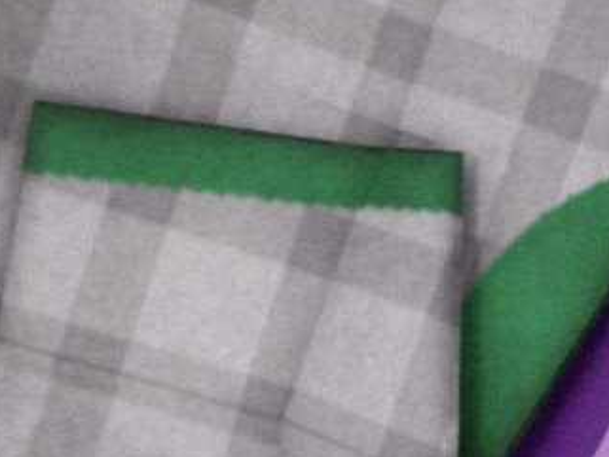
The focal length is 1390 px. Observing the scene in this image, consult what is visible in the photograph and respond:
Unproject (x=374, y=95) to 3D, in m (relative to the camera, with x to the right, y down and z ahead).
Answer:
(0.016, -0.030, 0.315)

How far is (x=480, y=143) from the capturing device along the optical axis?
12.26 inches

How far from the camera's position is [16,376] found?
0.308m

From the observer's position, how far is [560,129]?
30.6 centimetres

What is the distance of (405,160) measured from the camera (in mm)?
312

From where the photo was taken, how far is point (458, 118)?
1.024 ft

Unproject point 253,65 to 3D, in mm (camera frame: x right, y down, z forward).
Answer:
(-11, -35, 314)

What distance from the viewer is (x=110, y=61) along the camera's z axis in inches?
12.22

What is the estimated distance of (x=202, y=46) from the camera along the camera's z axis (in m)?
0.313

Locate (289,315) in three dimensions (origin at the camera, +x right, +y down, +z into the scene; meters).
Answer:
(-0.003, 0.020, 0.315)

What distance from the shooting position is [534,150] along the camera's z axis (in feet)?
1.007

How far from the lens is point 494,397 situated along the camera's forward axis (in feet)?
0.993
